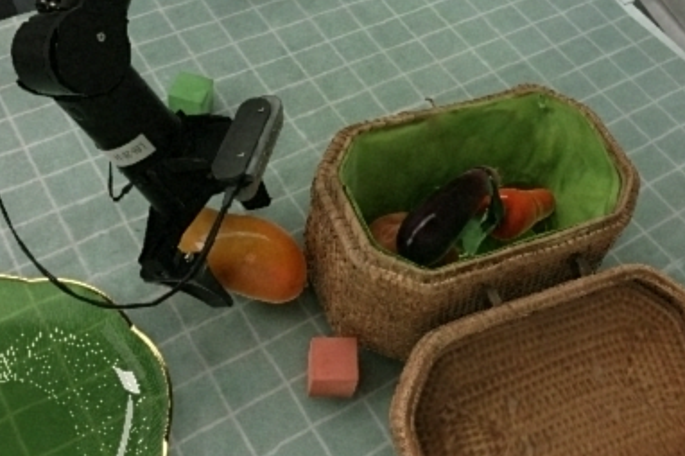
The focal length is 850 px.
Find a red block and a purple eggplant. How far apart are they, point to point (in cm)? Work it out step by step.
Red block: pixel (338, 354), depth ≈ 65.8 cm
Purple eggplant: pixel (458, 205), depth ≈ 67.5 cm
Gap across the image ≈ 14.8 cm
Depth gap = 67.5 − 65.8 = 1.7 cm
Distance = √(gap across the image² + depth gap²) = √(14.8² + 1.7²) = 14.9 cm
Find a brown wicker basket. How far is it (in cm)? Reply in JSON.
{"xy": [508, 340], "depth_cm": 64.5}
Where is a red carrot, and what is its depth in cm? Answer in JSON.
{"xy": [515, 218], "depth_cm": 68.9}
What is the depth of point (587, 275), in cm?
65.6
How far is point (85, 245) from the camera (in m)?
0.727
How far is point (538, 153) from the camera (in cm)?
78.7
